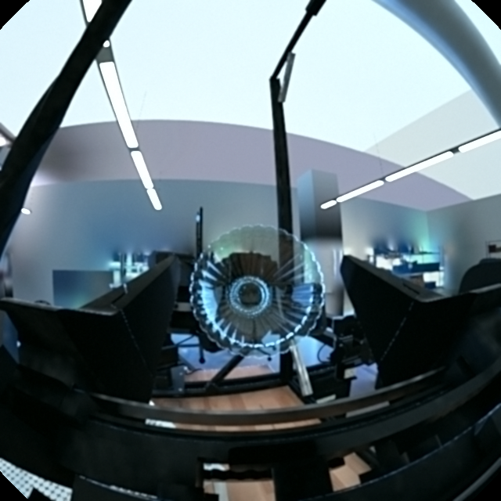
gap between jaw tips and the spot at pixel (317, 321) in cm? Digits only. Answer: 19
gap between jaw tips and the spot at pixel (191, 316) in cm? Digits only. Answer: 18
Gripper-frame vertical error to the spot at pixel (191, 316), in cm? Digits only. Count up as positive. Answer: -13
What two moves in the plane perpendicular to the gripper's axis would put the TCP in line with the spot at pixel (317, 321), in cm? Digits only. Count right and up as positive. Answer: (8, -14)
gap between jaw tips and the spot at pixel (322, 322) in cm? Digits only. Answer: 17
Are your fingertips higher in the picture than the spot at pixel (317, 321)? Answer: yes
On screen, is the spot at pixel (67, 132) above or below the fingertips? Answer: above
